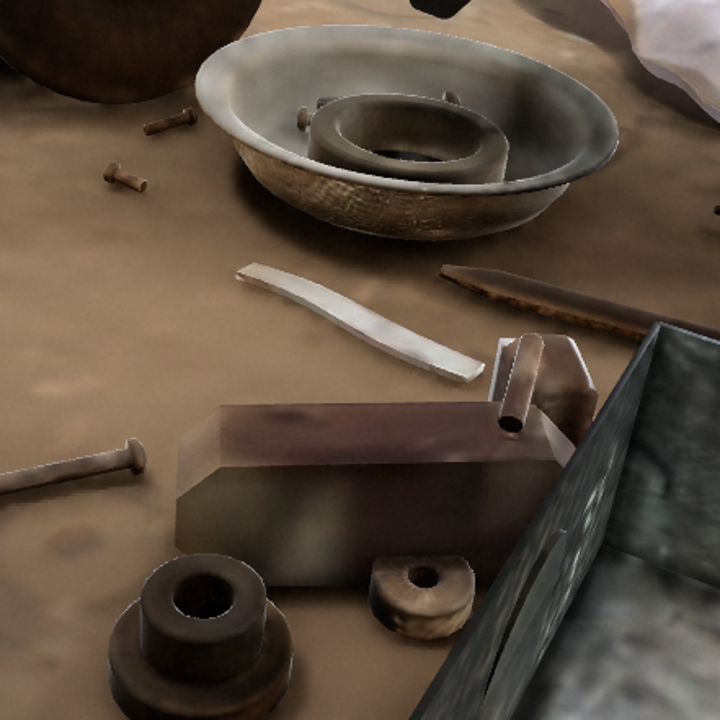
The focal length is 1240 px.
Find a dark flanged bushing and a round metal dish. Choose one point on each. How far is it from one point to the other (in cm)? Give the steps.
Dark flanged bushing: pixel (193, 611), depth ~ 17.2 cm
Round metal dish: pixel (521, 92), depth ~ 33.8 cm
Offset across the image ~ 11.9 cm
Depth offset = 33.8 - 17.2 = 16.6 cm
Total distance = sqrt(offset across the image**2 + depth offset**2) = sqrt(11.9**2 + 16.6**2) = 20.4 cm
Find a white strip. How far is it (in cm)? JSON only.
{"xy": [386, 337], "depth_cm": 25.0}
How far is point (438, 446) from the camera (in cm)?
18.4
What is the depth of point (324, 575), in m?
0.189
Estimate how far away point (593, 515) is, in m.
0.183
